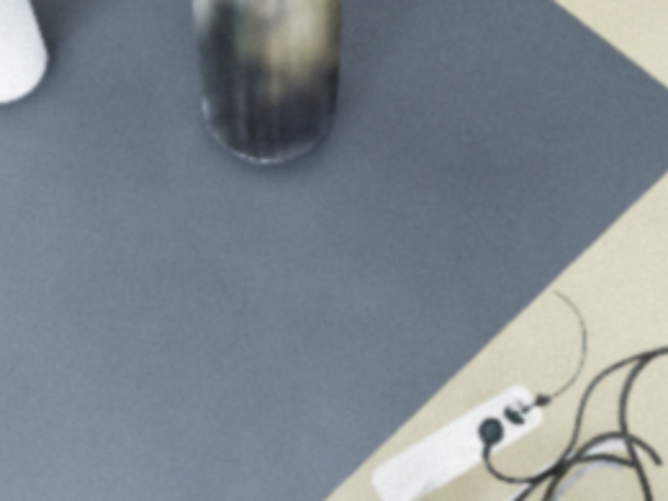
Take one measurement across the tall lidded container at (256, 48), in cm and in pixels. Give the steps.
Physical size ~ 8.6 cm
Opposite edges: (197, 48), (339, 48)
Size in pixels = 339 - 197 = 142 px
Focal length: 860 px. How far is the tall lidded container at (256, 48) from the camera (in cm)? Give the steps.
Depth = focal length * physical size / size in pixels = 860 * 8.6 / 142 = 52.1 cm
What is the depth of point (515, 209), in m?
0.589
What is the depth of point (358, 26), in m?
0.663
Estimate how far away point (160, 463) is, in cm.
52.9
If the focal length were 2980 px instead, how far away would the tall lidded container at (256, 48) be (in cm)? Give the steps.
Depth = focal length * physical size / size in pixels = 2980 * 8.6 / 142 = 180.5 cm
